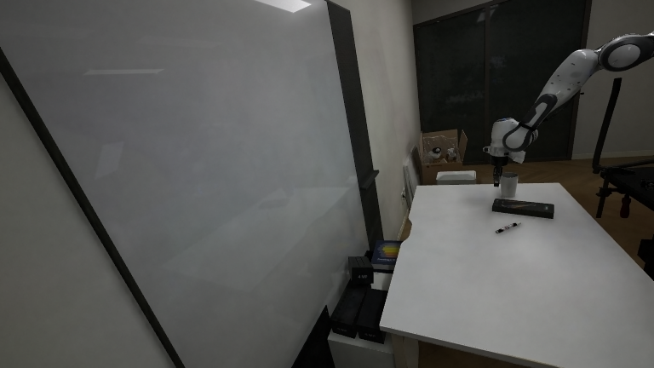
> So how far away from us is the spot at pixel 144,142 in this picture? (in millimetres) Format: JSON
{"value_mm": 495}
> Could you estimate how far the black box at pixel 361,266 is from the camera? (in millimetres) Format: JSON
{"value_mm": 1179}
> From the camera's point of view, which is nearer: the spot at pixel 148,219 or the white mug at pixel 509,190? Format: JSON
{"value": "spot at pixel 148,219"}
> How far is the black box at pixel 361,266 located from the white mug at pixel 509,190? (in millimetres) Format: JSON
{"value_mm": 964}
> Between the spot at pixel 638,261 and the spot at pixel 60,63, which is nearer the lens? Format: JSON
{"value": "spot at pixel 60,63"}
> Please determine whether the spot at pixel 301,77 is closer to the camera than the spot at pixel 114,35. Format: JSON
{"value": false}
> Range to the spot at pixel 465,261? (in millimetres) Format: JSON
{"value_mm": 1032}
